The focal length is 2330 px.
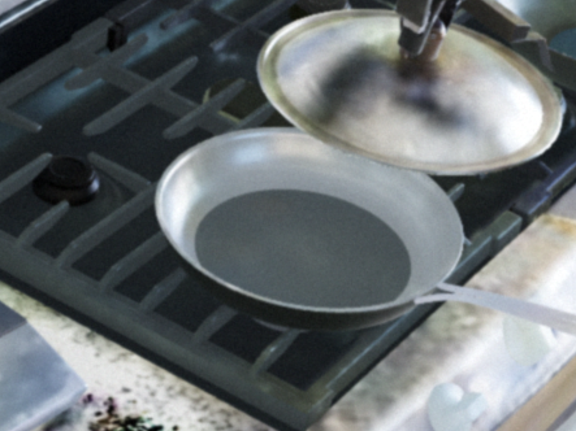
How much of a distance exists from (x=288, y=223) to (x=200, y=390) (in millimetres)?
210

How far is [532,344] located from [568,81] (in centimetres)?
34.3

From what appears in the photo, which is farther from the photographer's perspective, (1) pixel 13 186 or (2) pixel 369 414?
(1) pixel 13 186

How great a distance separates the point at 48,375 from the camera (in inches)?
72.14

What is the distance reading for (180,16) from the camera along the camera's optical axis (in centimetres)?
232.1

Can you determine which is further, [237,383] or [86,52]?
[86,52]

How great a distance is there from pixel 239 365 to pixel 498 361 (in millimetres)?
237

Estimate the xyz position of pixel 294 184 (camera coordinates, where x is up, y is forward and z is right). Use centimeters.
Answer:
(2.8, 210.0, 0.6)

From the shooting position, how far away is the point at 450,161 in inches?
76.42

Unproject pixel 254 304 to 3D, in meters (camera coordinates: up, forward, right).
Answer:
(-0.073, 1.901, -0.028)

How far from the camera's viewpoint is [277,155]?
210.2 cm

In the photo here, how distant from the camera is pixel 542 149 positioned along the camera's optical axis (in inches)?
77.90

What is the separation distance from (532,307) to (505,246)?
0.249 meters

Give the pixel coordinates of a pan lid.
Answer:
(488,94)

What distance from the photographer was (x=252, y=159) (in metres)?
2.095

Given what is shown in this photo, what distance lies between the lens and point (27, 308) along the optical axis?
77.32 inches

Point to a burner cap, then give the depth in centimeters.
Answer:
[55, 174], 211.5 centimeters

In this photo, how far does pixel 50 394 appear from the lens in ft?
5.973

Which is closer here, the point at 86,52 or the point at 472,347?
the point at 472,347

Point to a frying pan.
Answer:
[367, 240]

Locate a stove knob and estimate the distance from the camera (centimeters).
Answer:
[459,404], 192.9 centimeters
